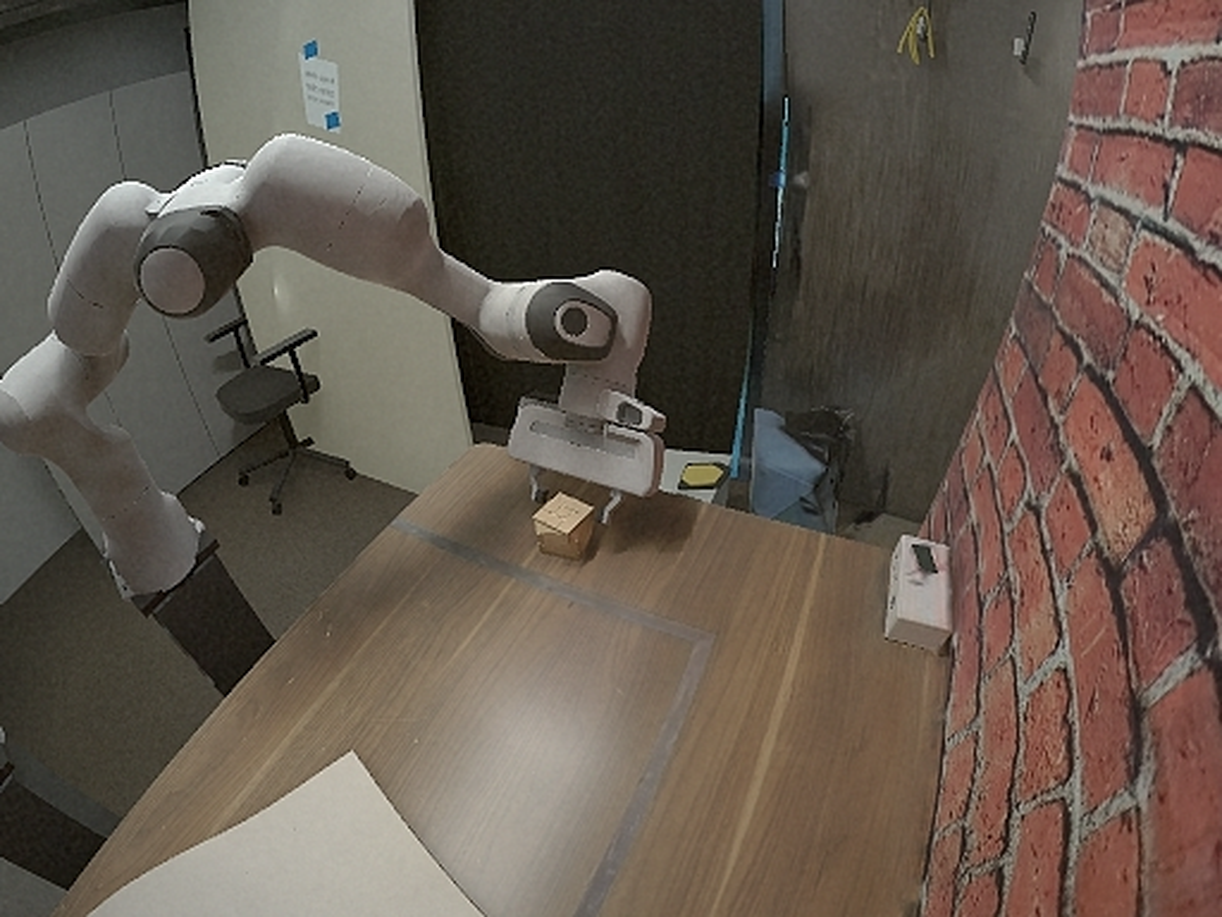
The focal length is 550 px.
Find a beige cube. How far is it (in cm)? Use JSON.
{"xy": [559, 540], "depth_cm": 65.9}
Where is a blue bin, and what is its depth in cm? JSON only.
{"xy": [793, 476], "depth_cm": 158.7}
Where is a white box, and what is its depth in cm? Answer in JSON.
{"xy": [922, 614], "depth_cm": 52.7}
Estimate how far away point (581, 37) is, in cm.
130.0
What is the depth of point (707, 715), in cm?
50.4
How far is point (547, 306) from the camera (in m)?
0.558
